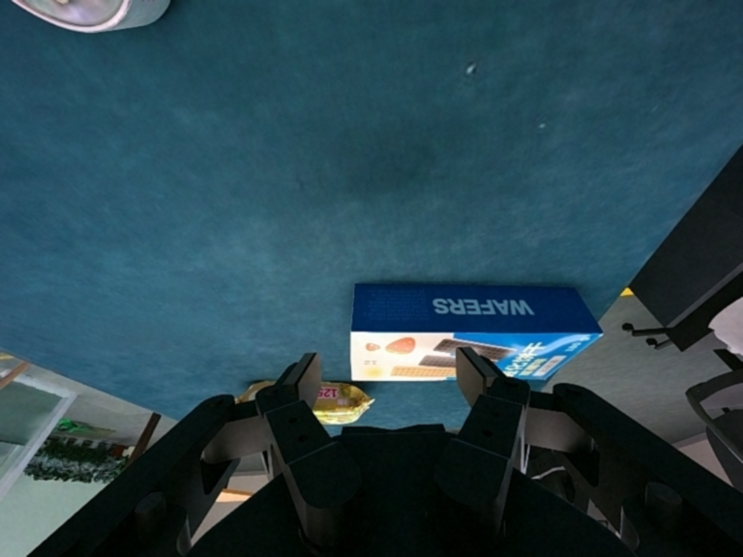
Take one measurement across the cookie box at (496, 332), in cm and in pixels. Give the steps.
Physical size ≈ 21.0 cm
Edges: (350, 332), (603, 332)
Apparent size = 603 - 350 = 253 px
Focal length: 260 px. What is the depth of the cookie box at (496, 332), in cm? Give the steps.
Depth = focal length * physical size / apparent size = 260 * 21.0 / 253 = 21.6 cm
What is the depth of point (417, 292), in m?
0.238
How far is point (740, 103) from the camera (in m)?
0.143
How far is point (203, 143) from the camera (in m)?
0.154
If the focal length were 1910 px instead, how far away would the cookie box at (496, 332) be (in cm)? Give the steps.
Depth = focal length * physical size / apparent size = 1910 * 21.0 / 253 = 158.5 cm
